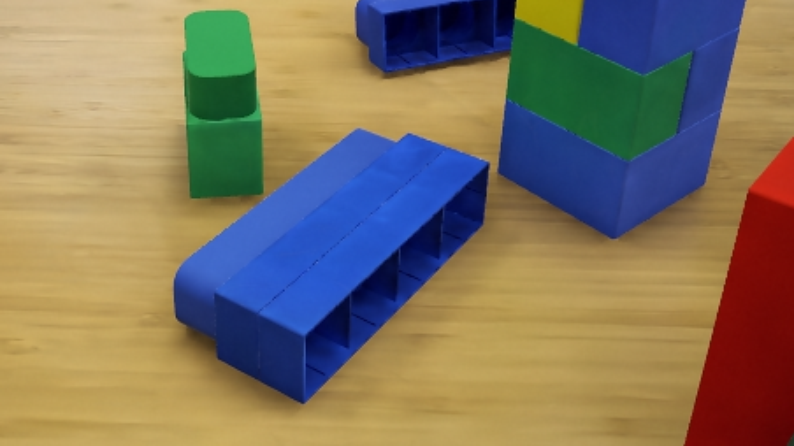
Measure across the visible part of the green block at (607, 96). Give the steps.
Physical span ≈ 6.9 cm
Edges: (507, 77), (681, 110)
Span in pixels = √((681 - 507)² + (110 - 77)²) = 177 px
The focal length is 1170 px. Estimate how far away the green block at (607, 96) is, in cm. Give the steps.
Depth = focal length × physical span / span in pixels = 1170 × 6.9 / 177 = 45.6 cm
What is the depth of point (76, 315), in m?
0.434
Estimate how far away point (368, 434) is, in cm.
38.3
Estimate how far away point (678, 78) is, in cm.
44.8
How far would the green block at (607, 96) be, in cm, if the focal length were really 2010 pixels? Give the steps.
Depth = focal length × physical span / span in pixels = 2010 × 6.9 / 177 = 78.4 cm
